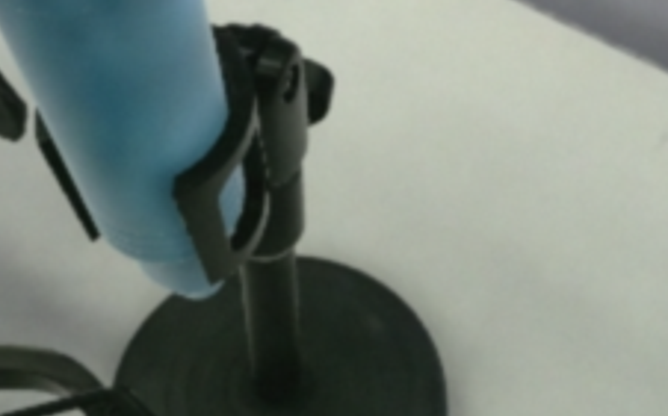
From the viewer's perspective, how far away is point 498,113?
0.515 m

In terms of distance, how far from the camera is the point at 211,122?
225 millimetres

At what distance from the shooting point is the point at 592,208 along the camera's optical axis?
485 mm

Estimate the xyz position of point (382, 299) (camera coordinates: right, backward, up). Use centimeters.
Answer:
(1.7, -44.2, -3.2)

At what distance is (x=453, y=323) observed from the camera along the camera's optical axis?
0.457 metres

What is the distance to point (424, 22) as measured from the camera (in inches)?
21.50

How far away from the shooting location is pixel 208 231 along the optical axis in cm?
24.3

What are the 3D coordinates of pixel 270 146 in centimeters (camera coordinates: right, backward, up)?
(-1.5, -29.2, 1.4)

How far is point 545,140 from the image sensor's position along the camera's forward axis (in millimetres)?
506

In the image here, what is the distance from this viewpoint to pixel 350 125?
513 millimetres

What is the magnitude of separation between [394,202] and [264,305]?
13.9cm

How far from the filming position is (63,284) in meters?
0.473

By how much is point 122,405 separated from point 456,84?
0.317 metres

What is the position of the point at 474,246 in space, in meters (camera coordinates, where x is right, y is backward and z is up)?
(0.054, -0.477, -0.015)
